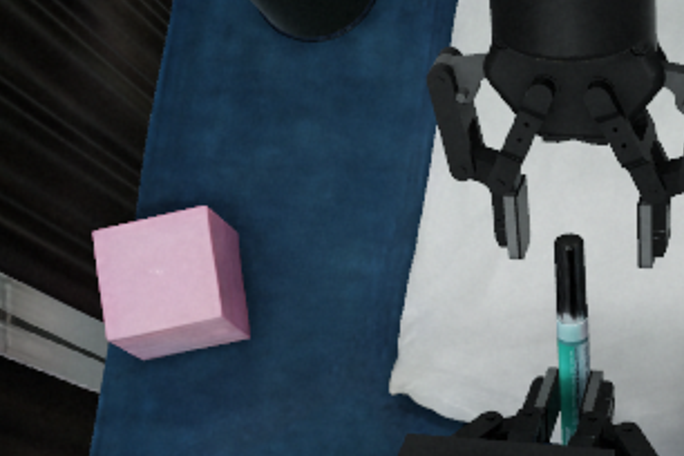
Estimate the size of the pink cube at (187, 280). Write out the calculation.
Physical span: about 8.9 cm
Edges: (101, 293), (241, 273)
Apparent span = sqrt((241 - 101)^2 + (293 - 273)^2) = 141 px
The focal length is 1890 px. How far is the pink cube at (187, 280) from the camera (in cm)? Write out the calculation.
Distance = focal length * physical span / apparent span = 1890 * 8.9 / 141 = 119.3 cm
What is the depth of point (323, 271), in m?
1.174
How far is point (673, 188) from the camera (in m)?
0.882
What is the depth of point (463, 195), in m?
1.167
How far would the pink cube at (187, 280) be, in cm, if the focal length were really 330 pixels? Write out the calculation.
Distance = focal length * physical span / apparent span = 330 * 8.9 / 141 = 20.8 cm
